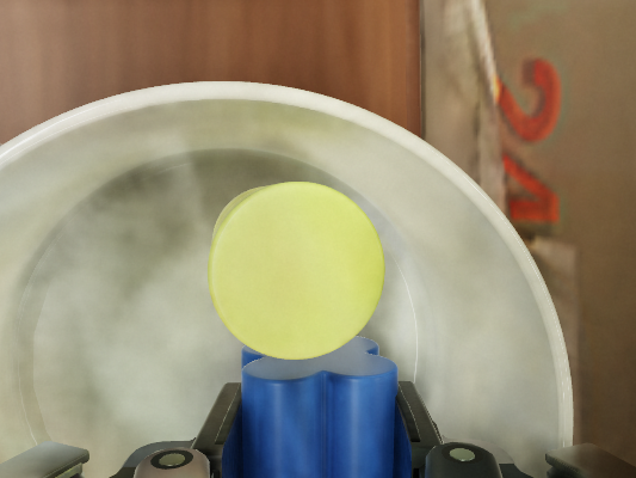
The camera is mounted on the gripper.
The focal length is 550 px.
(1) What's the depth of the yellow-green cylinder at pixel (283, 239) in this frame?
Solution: 90 millimetres
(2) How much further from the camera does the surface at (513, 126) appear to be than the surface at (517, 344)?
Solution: 46 millimetres
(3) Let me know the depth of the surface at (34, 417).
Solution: 141 millimetres
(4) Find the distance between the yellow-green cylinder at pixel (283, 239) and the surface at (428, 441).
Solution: 47 millimetres
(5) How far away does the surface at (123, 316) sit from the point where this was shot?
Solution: 143 millimetres
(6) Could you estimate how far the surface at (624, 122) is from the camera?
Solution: 124 millimetres
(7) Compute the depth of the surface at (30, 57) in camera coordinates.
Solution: 137 millimetres
